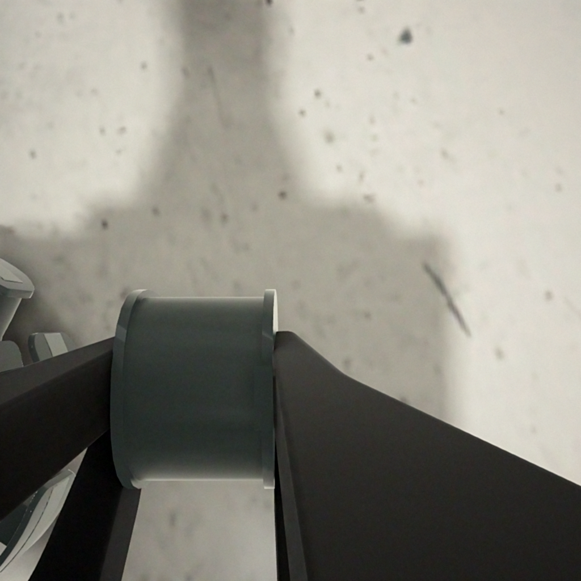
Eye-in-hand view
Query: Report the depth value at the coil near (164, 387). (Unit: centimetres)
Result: 7.9
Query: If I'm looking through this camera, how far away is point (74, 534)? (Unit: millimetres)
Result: 79
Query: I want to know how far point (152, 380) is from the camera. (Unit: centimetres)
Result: 7.9
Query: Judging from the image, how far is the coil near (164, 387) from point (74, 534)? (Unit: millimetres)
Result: 22
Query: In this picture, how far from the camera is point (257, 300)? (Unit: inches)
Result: 3.5
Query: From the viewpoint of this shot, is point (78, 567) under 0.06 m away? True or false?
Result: false
